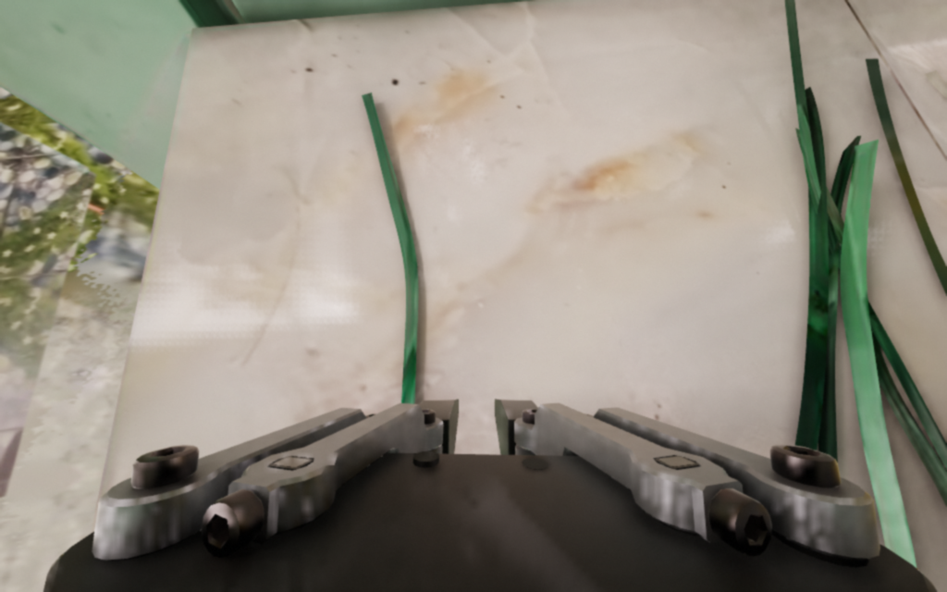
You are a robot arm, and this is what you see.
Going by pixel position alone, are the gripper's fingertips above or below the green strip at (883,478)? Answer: above
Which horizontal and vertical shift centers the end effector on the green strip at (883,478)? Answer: 219 millimeters to the right, 43 millimeters down
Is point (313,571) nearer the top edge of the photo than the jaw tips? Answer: no
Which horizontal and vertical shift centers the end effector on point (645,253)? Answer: 118 millimeters to the right, 90 millimeters up
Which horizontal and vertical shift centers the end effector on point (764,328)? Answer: 186 millimeters to the right, 38 millimeters up
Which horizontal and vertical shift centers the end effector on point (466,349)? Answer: 6 millimeters to the left, 25 millimeters up
